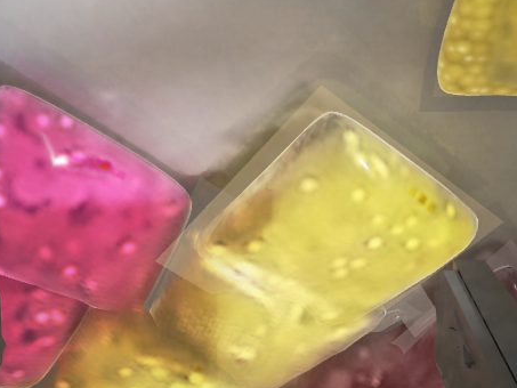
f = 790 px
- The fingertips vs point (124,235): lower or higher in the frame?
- lower
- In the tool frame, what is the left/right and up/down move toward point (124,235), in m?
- left: 0.022 meters, then down: 0.016 meters
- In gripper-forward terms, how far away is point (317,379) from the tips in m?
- 0.069 meters
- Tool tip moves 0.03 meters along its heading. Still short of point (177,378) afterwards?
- yes
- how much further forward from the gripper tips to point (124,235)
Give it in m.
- 0.056 meters
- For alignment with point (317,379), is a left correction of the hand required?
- no
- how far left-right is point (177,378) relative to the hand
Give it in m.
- left: 0.012 meters
